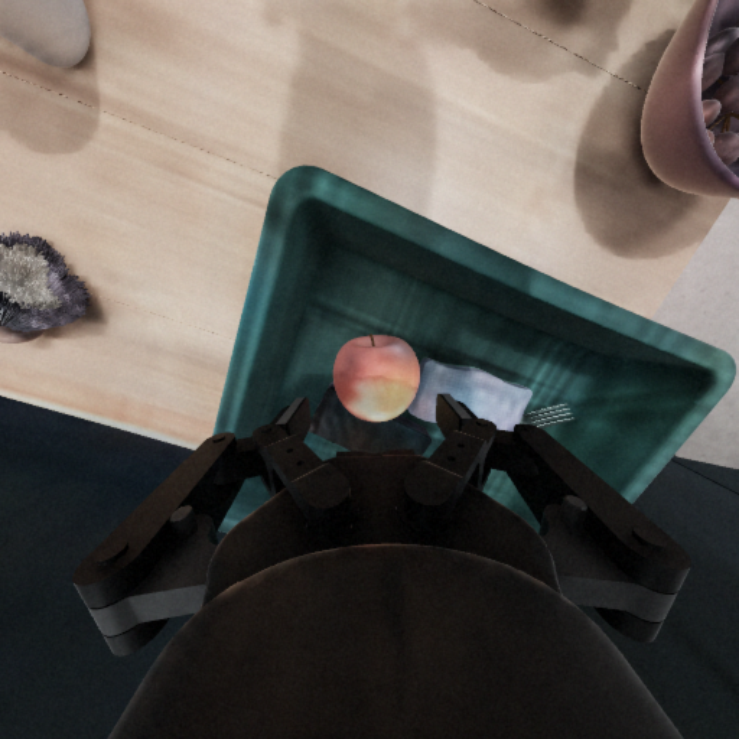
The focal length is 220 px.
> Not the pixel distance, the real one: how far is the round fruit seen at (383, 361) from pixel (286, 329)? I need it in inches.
approximately 3.5 in
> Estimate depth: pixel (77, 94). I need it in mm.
approximately 174 mm
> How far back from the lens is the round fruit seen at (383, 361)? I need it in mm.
approximately 159 mm
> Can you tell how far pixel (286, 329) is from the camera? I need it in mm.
approximately 185 mm
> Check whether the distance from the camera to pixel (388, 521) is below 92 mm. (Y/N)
Y
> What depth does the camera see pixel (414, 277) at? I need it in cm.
approximately 20.1 cm
